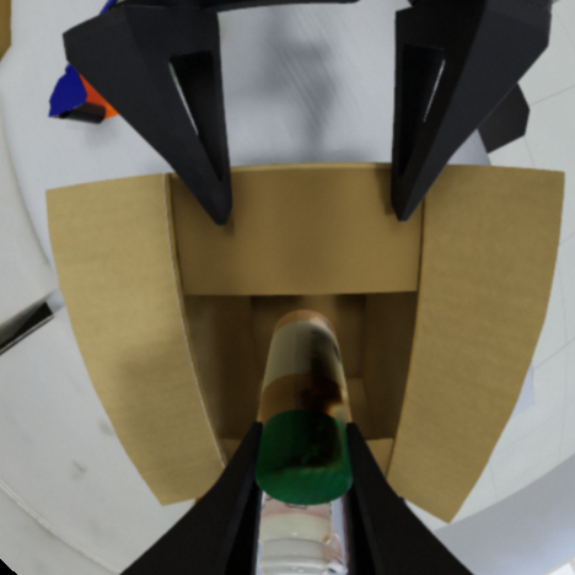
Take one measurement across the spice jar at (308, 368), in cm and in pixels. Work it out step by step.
Real span ~ 3.4 cm
Edge pixels: (266, 367), (342, 369)
Span in pixels = sqrt((342 - 266)**2 + (369 - 367)**2) = 76 px
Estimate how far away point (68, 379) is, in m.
0.219
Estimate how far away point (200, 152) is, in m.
0.079
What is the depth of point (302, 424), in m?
0.087
